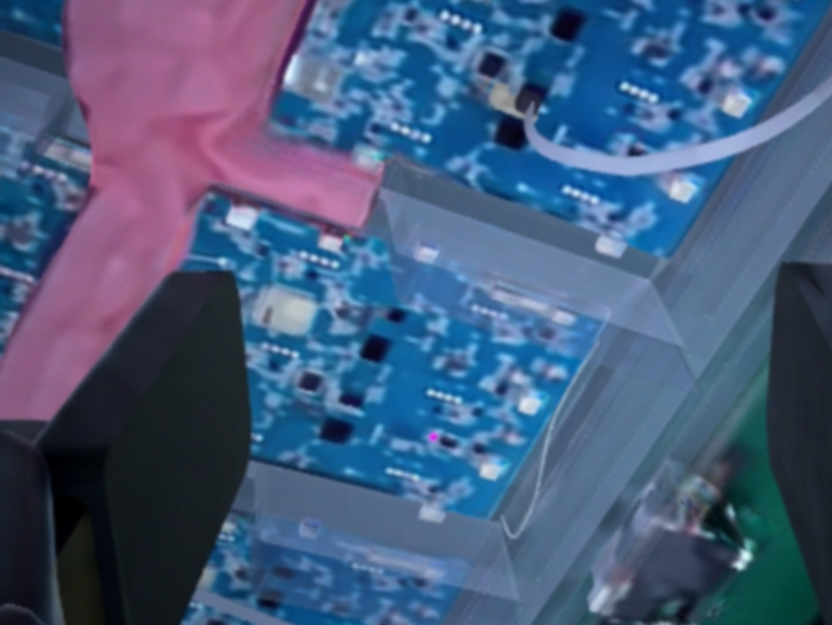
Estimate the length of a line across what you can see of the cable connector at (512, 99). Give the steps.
Real size: about 1.6 cm
Edge pixels: (490, 90), (538, 110)
Apparent size = sqrt((538 - 490)^2 + (110 - 90)^2) = 52 px
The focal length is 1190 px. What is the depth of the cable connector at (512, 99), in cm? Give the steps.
Distance from the camera = focal length * real size / apparent size = 1190 * 1.6 / 52 = 36.6 cm
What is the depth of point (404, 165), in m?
0.382
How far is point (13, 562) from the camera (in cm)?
6.4
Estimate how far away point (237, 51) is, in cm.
33.9
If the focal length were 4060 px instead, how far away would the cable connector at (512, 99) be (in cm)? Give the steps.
Distance from the camera = focal length * real size / apparent size = 4060 * 1.6 / 52 = 124.9 cm
